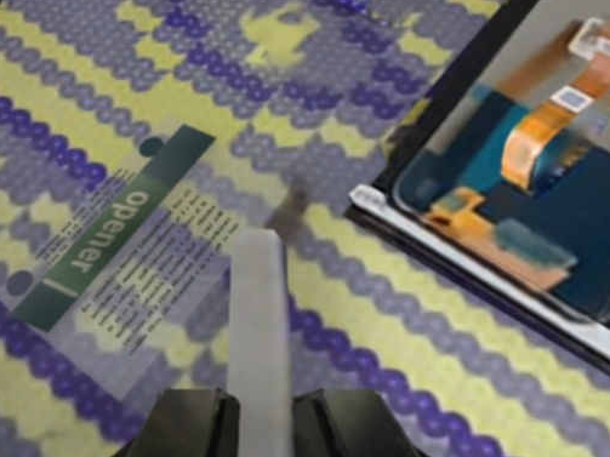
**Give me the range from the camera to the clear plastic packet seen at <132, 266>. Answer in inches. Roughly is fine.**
roughly 6 in

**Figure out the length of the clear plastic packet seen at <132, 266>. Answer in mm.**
roughly 86 mm

